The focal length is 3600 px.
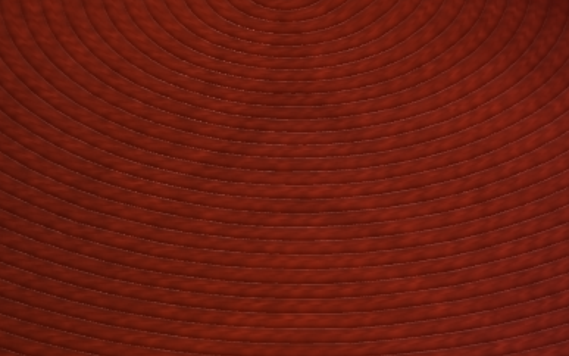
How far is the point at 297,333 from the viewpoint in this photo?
71.8 cm

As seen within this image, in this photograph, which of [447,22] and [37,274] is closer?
[37,274]

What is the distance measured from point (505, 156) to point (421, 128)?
21mm

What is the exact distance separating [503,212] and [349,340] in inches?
2.08

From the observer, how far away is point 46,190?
757 mm

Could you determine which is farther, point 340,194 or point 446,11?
point 446,11

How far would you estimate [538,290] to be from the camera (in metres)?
0.728

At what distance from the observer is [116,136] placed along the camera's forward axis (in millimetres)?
772

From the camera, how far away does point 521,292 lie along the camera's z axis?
2.388ft

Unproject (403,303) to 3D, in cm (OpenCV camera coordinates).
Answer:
(2.4, 2.5, 72.5)

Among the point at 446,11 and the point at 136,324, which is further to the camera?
the point at 446,11

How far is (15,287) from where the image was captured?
2.398ft

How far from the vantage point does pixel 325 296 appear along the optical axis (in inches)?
28.65

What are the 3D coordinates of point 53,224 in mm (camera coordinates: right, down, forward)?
(-48, 10, 748)

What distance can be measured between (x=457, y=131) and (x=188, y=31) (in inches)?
2.75

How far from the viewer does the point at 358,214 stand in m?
0.749

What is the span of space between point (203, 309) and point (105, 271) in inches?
0.94

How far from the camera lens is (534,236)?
743mm

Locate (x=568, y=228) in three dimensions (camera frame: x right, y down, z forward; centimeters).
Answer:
(5.9, 1.0, 74.5)

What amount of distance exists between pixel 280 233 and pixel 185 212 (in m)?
0.021
